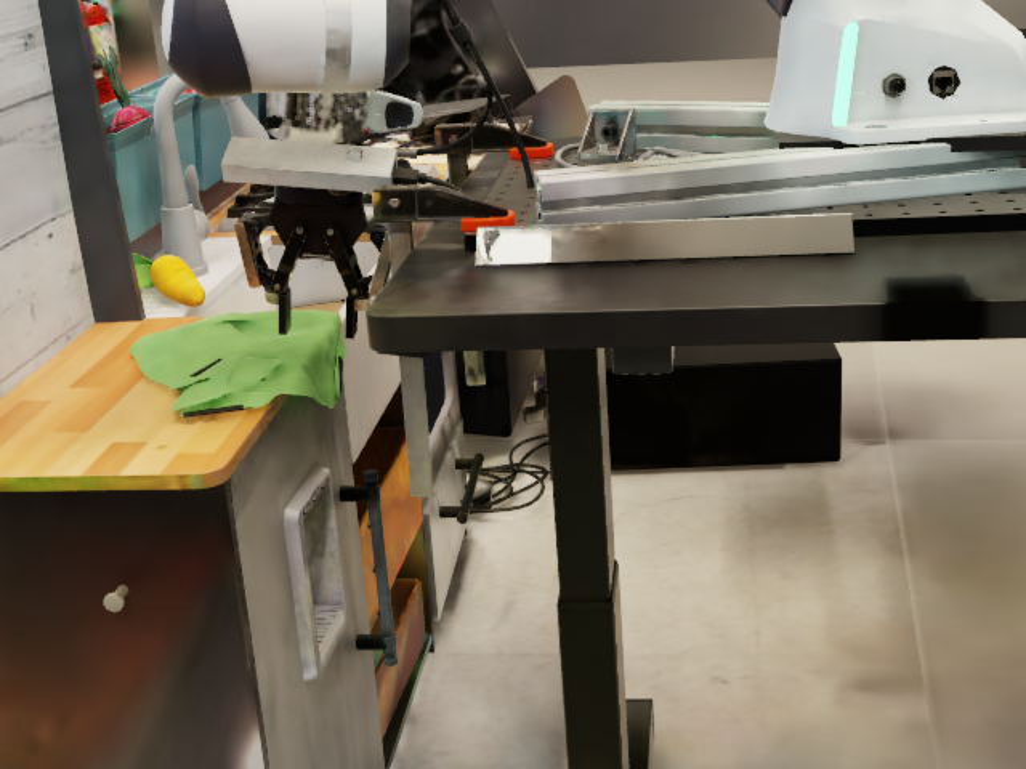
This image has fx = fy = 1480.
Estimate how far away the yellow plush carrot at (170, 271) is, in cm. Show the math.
True size ≈ 4.3 cm
Endpoints: (162, 294), (176, 256)
Size in the image = √((176 − 162)² + (294 − 256)²) = 40 px
Depth = focal length × true size / size in the image = 1480 × 4.3 / 40 = 159.1 cm
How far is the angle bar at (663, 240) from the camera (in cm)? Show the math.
True size ≈ 25.9 cm
Endpoints: (476, 247), (852, 233)
Size in the image = √((852 − 476)² + (247 − 233)²) = 376 px
Depth = focal length × true size / size in the image = 1480 × 25.9 / 376 = 101.9 cm
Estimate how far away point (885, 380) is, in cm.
278.2
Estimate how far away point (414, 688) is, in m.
1.819
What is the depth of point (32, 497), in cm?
116.0
